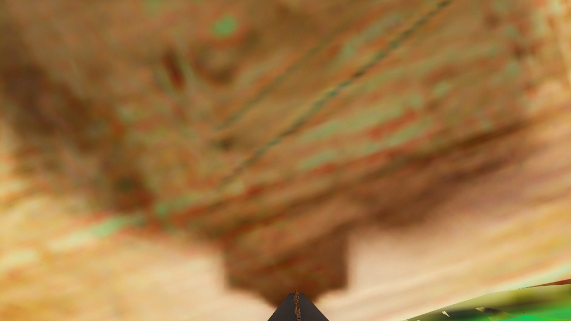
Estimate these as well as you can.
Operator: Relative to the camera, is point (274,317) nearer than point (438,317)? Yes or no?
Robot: Yes
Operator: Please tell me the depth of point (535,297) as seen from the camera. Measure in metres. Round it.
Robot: 0.13
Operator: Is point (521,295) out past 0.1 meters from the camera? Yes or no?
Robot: Yes
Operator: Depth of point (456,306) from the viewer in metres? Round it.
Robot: 0.13
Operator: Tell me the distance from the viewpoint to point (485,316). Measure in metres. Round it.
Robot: 0.13
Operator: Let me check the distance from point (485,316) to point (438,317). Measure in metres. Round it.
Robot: 0.01
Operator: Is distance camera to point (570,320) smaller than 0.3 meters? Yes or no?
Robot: Yes
